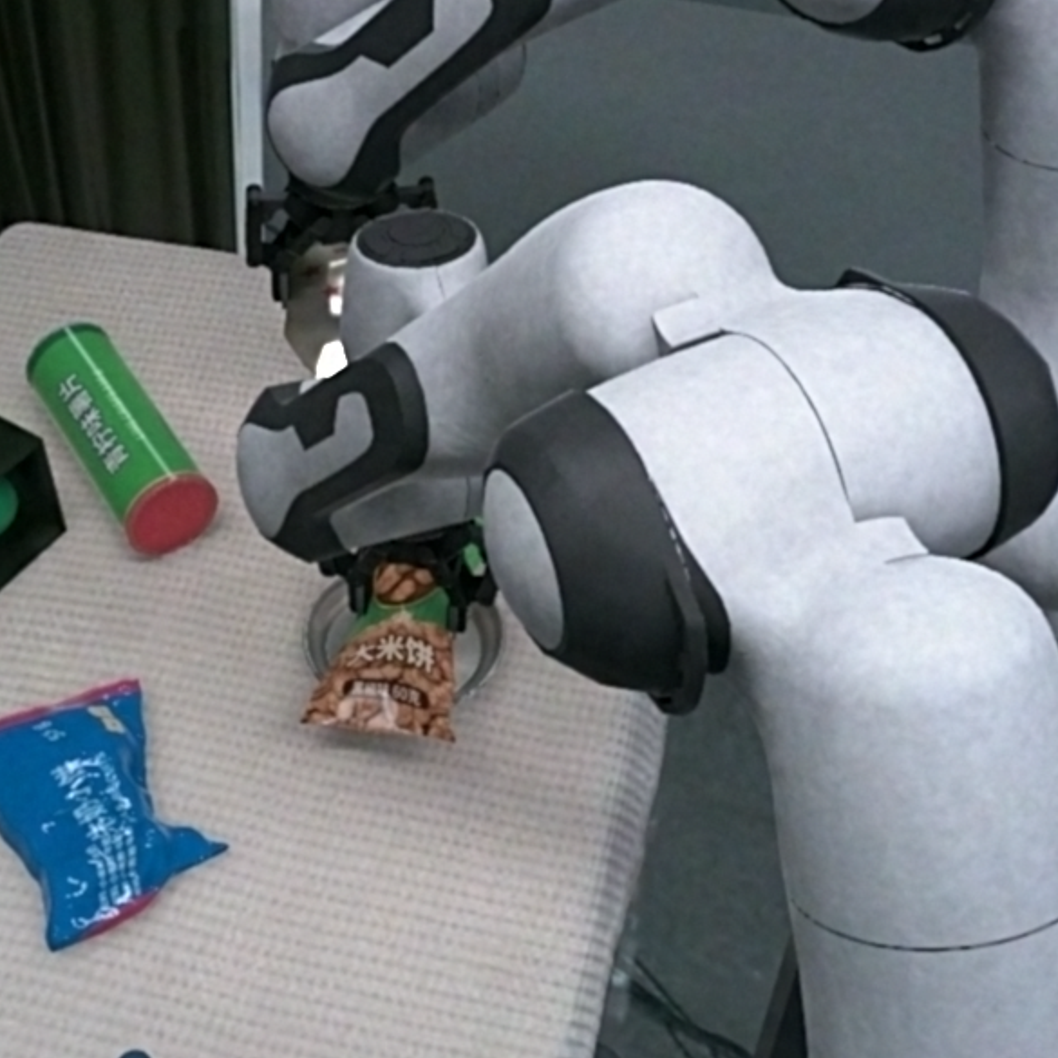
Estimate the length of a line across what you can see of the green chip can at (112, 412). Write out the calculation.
Actual span: about 6.9 cm
Edge pixels: (68, 443), (145, 390)
Apparent span = sqrt((145 - 68)^2 + (443 - 390)^2) = 93 px
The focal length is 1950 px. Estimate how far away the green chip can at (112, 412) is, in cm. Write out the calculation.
Distance from the camera = focal length * actual span / apparent span = 1950 * 6.9 / 93 = 144.7 cm
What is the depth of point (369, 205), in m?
1.40
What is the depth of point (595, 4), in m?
1.05
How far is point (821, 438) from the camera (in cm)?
66.8
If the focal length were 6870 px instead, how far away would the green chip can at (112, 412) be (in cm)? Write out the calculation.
Distance from the camera = focal length * actual span / apparent span = 6870 * 6.9 / 93 = 509.7 cm
